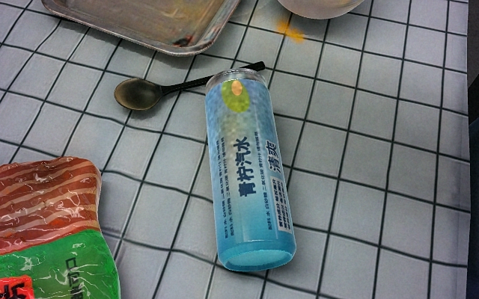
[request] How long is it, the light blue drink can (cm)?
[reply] 15.2 centimeters end to end.
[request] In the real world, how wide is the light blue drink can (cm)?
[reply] Probably around 5.1 centimeters.
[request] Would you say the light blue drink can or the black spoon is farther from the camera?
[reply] The farther one is the black spoon.
